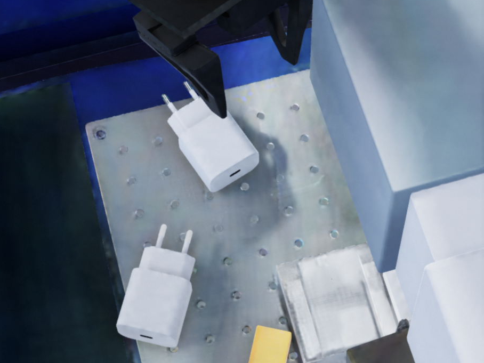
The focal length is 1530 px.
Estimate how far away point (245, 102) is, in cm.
108.9
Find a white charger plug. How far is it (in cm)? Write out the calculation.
Position in the image: (213, 138)
Endpoints: (181, 150), (231, 115)
Apparent span = sqrt((231 - 181)**2 + (150 - 115)**2) = 61 px
True span ~ 4.2 cm
Depth = focal length * true span / apparent span = 1530 * 4.2 / 61 = 105.3 cm
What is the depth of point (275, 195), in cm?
105.7
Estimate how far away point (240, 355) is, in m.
1.01
